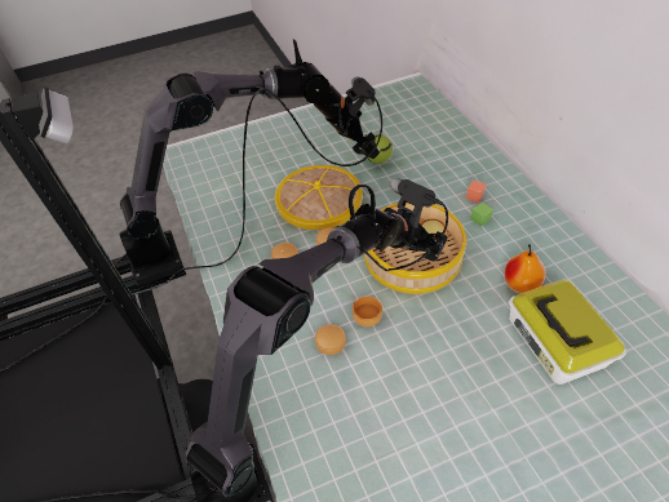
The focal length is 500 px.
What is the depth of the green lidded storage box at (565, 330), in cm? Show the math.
True span ≈ 18.0 cm
Edges: (536, 289), (594, 371)
Apparent span = √((594 - 536)² + (371 - 289)²) = 100 px
Depth = focal length × true span / apparent span = 500 × 18.0 / 100 = 90.0 cm
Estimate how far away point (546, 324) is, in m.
0.909
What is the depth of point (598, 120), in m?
1.010
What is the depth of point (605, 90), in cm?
97.2
